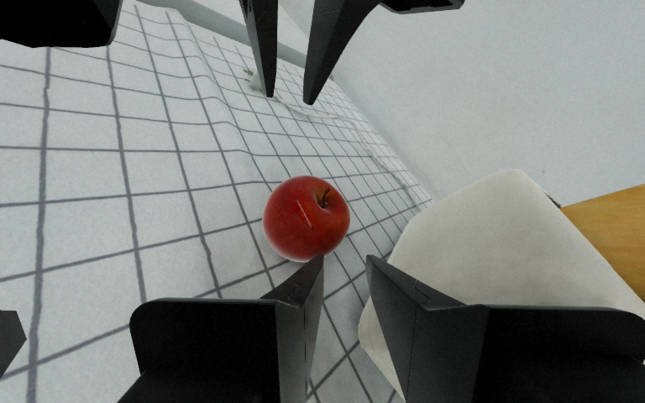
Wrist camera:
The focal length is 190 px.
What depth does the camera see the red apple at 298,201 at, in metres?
Roughly 0.140 m
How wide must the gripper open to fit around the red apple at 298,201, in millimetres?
Roughly 76 mm
